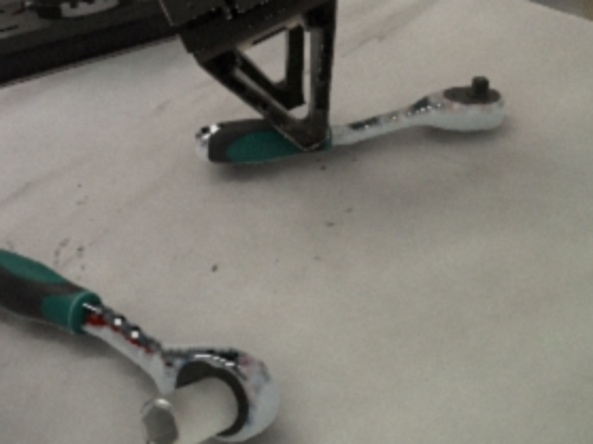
How far away does the socket wrench at [234, 389] sit from the point where this was shot? (Unit: centimetres) No need to be exact.
=> 24 centimeters.
How far away does the spot at [43, 147] sit from the point where this was shot? (Unit: centimetres) No need to be exact.
=> 44 centimeters.
How far away does the spot at [470, 105] sit from the point where this was shot? (Unit: centimetres) No need to be exact.
=> 40 centimeters.
How far away does the spot at [402, 30] sit from the point where this was shot? (Unit: centimetres) No need to be exact.
=> 54 centimeters.
How far away does the spot at [387, 66] sit from the point where this was shot? (Unit: centimetres) No need to be exact.
=> 49 centimeters.
How far away does the spot at [209, 408] sit from the point where this was shot? (Unit: centimetres) No need to be exact.
=> 23 centimeters.
